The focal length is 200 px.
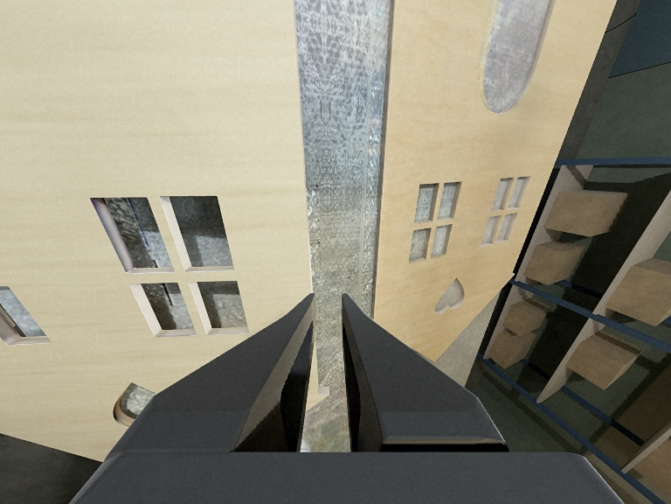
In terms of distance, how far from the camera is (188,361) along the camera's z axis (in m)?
0.312

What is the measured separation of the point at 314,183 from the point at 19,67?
308 millimetres

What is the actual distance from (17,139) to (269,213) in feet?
0.789

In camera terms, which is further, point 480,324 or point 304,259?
point 480,324

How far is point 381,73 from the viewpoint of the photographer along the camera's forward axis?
0.343 m

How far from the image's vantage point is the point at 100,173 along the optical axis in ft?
0.664

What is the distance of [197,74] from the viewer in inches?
6.93

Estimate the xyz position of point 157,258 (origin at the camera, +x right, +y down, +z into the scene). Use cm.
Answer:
(-29.1, 1.1, 32.1)

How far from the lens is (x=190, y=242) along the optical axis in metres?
0.330

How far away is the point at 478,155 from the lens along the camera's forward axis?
1.557 feet

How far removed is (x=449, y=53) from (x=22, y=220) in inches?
26.07

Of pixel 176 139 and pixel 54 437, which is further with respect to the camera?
pixel 54 437

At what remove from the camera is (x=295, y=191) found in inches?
8.63

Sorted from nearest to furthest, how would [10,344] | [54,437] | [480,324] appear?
[10,344], [54,437], [480,324]

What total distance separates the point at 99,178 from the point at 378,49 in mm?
432

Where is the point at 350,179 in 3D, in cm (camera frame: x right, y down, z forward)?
(3.1, -14.5, 39.3)

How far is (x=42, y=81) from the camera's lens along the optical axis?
0.566ft
